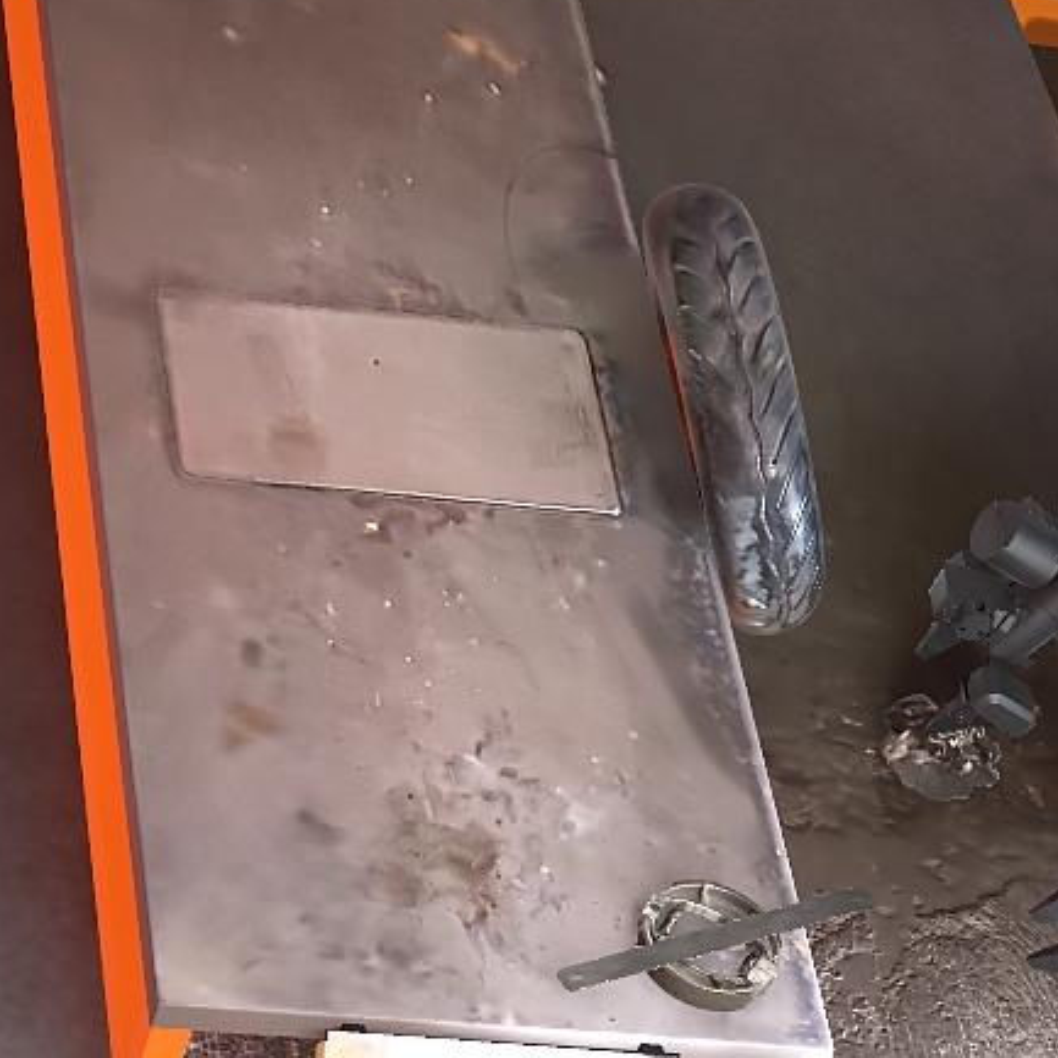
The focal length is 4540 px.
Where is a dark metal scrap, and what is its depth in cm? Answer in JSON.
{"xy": [907, 746], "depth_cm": 406.2}
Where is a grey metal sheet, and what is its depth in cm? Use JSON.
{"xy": [409, 431], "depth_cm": 393.0}
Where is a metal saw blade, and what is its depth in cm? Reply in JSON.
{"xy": [707, 939], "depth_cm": 356.6}
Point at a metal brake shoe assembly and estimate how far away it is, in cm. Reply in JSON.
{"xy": [690, 976], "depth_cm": 354.8}
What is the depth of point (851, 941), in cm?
390.4
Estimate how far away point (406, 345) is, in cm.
401.0
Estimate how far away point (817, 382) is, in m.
4.429
